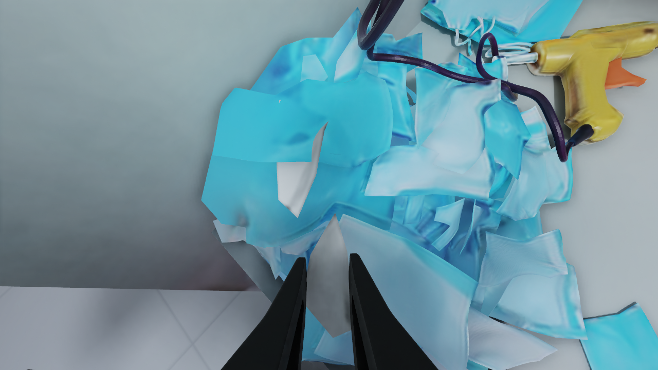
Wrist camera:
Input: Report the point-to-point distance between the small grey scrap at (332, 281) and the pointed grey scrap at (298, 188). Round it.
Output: about 5 centimeters
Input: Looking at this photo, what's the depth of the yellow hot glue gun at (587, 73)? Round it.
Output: about 22 centimeters
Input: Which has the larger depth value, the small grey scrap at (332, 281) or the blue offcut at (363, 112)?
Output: the blue offcut
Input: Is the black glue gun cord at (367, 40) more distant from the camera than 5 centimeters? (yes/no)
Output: yes
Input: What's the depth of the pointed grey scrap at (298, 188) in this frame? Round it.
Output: about 14 centimeters
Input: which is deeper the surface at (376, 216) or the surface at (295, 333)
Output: the surface at (376, 216)
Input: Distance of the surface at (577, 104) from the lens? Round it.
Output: about 22 centimeters
